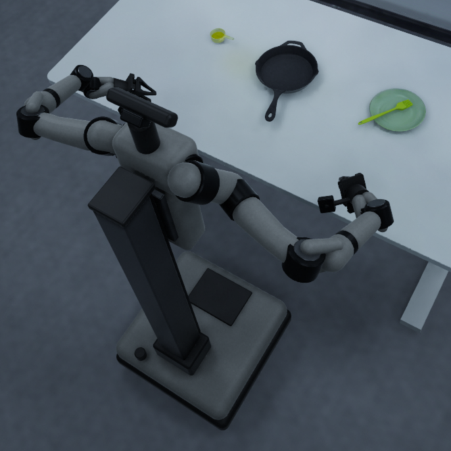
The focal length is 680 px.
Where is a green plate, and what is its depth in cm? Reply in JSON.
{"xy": [395, 119], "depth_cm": 223.6}
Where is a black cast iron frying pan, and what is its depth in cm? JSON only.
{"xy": [300, 63], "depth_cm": 242.9}
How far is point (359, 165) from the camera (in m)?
2.147
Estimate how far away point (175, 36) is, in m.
2.587
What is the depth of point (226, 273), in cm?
256.5
